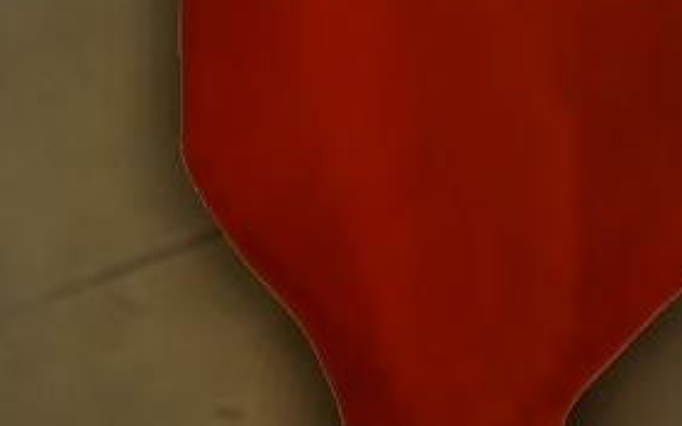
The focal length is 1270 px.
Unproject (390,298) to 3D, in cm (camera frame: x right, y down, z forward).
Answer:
(0.5, 0.8, 11.6)

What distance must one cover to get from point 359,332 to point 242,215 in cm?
1.5

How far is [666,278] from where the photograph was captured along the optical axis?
0.378ft

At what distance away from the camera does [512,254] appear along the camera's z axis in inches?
4.53

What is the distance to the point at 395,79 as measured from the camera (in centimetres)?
11.6

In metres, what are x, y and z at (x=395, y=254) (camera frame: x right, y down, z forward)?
(0.005, 0.004, 0.116)

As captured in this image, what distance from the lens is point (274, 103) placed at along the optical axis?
0.387 feet

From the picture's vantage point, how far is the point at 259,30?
4.65 inches

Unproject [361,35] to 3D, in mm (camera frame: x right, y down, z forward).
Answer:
(2, -16, 117)

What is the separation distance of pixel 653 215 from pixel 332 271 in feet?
0.098

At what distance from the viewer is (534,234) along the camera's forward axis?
0.377 feet

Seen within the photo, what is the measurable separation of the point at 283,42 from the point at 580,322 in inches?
1.47

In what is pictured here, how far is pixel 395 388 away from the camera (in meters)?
0.116

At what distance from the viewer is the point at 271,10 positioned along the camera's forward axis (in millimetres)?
118

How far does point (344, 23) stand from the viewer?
11.7cm

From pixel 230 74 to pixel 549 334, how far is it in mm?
38

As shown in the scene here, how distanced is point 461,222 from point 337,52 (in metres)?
0.019
